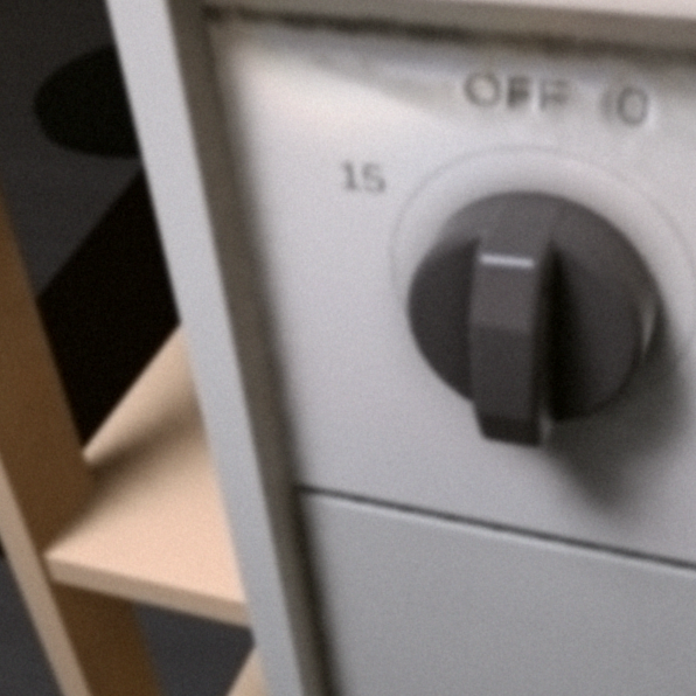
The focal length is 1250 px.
Q1. What is the distance between pixel (120, 245) and the oven knob at (530, 308), measured point to point?
A1. 0.98 m.

Q2. Camera distance of pixel (641, 473)?
A2. 0.23 m.

Q3. Which object has the greater depth, pixel (522, 604) or the oven knob at (530, 308)?
A3. Pixel (522, 604).

Q4. In this picture, how far from the camera is pixel (669, 684)?
A4. 0.26 m.

Q5. From the camera, how far is pixel (475, 255)?
A5. 0.19 m.

Q6. For this image, determine the depth of pixel (33, 217).
A6. 1.20 m.

